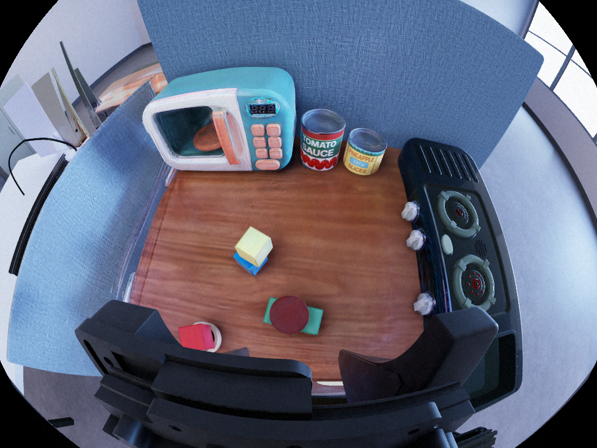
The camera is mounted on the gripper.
Estimate depth: the tomato sauce can at column 315, row 144. Round it.

The tomato sauce can at column 315, row 144 sits about 32 cm away.

what is distance of the spot at pixel column 405, row 251 to the camera
Round it.

I'd say 30 cm.

Quick one: depth of the dark red round block at column 292, row 313? Round it.

Looks like 22 cm.

